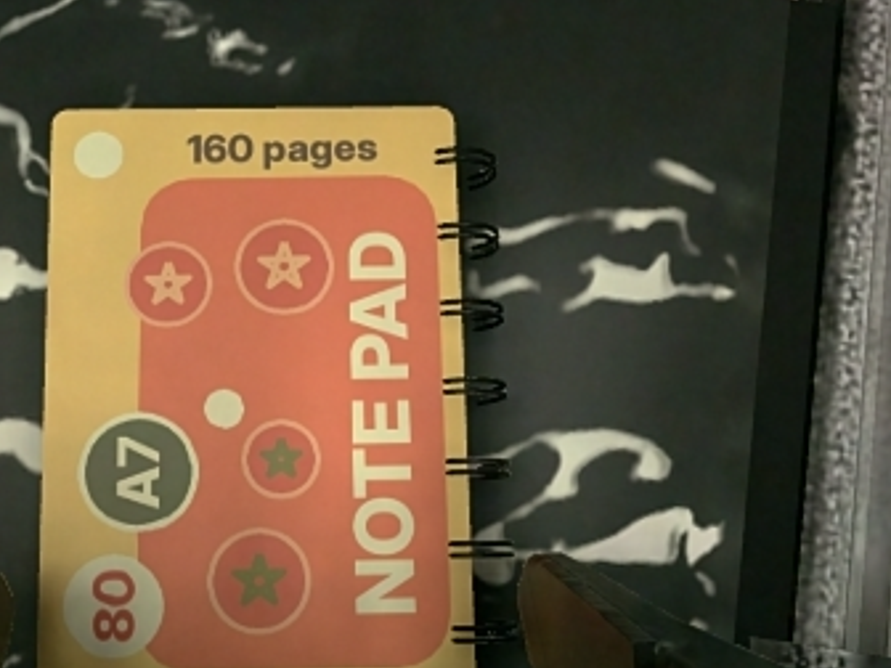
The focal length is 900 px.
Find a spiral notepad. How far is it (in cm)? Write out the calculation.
Location: (242, 446)
Endpoints: (45, 406), (498, 402)
Size in pixels = sqrt((498 - 45)^2 + (406 - 402)^2) = 453 px
Physical size: about 8.4 cm
Depth = focal length * physical size / size in pixels = 900 * 8.4 / 453 = 16.7 cm
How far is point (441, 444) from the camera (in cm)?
16.0
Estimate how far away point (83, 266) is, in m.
0.164
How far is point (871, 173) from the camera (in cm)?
18.6
